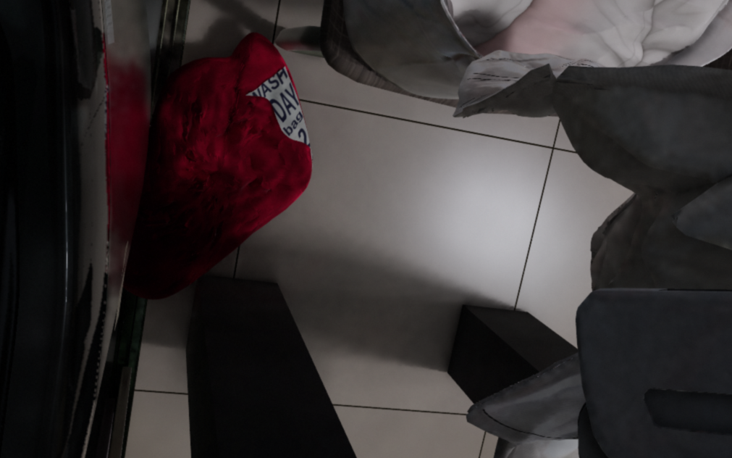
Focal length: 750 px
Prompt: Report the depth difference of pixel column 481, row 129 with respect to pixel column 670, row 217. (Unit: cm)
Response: 93.4

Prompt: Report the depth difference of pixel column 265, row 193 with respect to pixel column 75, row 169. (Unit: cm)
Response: 81.6

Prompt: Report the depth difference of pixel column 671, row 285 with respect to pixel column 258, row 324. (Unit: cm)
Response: -66.7

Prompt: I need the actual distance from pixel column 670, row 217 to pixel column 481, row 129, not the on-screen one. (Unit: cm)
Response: 95.1

